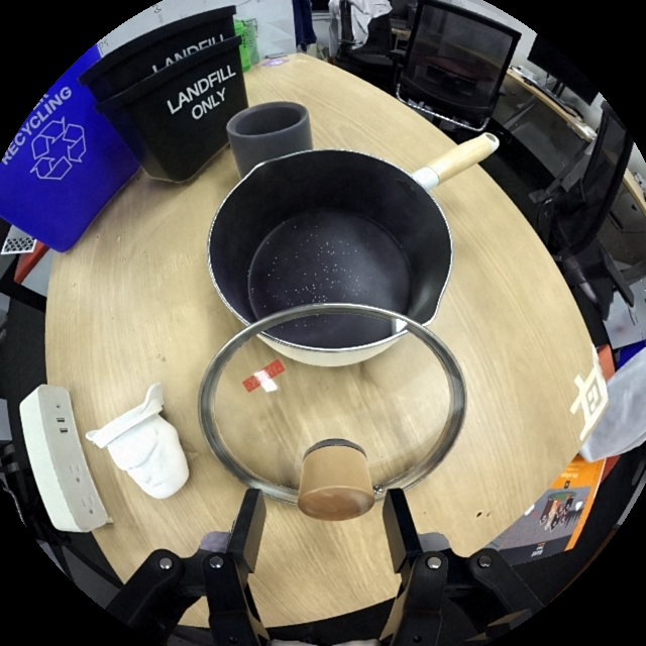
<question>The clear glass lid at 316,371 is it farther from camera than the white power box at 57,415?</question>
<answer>No</answer>
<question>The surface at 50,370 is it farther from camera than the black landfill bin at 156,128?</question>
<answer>Yes</answer>
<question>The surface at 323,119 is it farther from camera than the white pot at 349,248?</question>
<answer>Yes</answer>
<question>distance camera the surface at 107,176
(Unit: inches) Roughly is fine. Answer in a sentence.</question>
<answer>The distance from the camera to the surface at 107,176 is 9 inches.</answer>
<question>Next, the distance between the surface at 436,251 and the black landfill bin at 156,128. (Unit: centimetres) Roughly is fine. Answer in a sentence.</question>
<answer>The distance of the surface at 436,251 from the black landfill bin at 156,128 is about 30 centimetres.</answer>
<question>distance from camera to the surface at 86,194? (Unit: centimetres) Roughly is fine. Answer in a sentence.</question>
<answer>The depth of the surface at 86,194 is 22 centimetres.</answer>
